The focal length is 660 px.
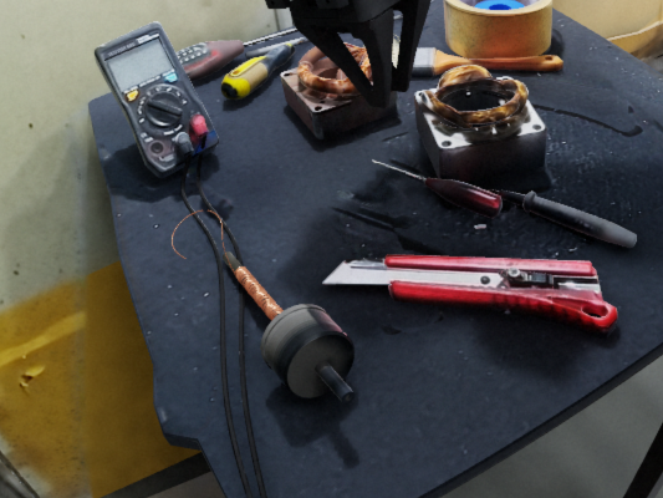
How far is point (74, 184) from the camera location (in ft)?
2.345

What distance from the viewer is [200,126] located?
0.498m

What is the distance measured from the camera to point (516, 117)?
0.446 metres

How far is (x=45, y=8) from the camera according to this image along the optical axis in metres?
0.580

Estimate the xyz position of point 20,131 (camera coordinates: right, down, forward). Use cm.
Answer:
(-33.4, -12.5, 64.5)

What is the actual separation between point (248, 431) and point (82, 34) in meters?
0.465

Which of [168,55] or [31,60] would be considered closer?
[168,55]

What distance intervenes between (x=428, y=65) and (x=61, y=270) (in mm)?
509

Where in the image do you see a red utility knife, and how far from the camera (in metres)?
(523, 293), 0.372 metres

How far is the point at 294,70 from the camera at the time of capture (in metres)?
0.559

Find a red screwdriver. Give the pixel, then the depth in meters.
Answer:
[473,194], 0.435 meters

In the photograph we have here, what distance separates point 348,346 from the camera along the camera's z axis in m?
0.347

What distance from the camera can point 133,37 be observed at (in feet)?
1.641

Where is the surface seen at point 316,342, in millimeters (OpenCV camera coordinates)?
(-8, 48, 334)

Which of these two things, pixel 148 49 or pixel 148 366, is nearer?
pixel 148 49

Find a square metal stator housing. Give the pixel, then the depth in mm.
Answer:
(489, 131), 439 mm

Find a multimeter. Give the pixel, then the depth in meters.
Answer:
[134,74], 0.500 meters

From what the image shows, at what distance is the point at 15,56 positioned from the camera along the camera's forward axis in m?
0.595

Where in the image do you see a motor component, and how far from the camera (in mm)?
(314, 352), 336 mm

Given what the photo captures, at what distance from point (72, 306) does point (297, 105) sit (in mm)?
459

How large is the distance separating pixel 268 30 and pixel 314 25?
13.54 inches
